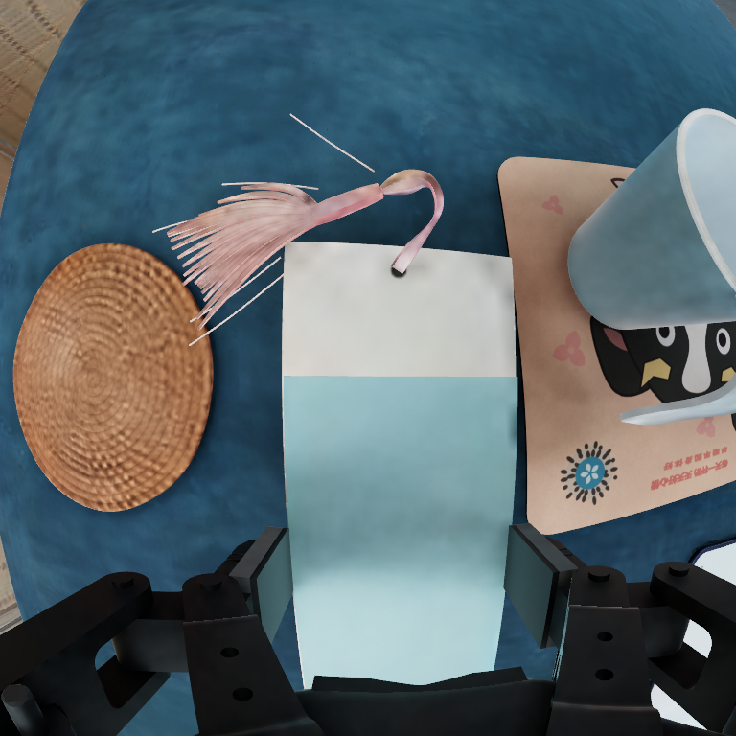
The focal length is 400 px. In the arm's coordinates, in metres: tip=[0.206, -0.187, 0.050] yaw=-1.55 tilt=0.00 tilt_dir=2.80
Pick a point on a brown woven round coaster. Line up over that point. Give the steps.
Brown woven round coaster: at (103, 327)
Going straight down, the gripper lands at: (392, 493)
Gap right in the picture ≈ -0.157 m
Gap up in the picture ≈ 0.081 m
Picture right, in the arm's axes = (cos(yaw), sin(yaw)) = (cos(-1.55), sin(-1.55)) = (0.021, -1.000)
Picture up, in the arm's axes = (-sin(yaw), cos(yaw)) = (1.000, 0.021)
Move = gap right × picture right + gap up × picture up = -0.157 × (0.021, -1.000) + 0.081 × (1.000, 0.021) = (0.078, 0.159) m
Goal = tip + move = (0.206, -0.187) + (0.078, 0.159) = (0.284, -0.028) m
Length of the move = √(0.078² + 0.159²) = 0.177 m
Already lined up (within 0.02 m)? 0.177 ≥ 0.02, so no
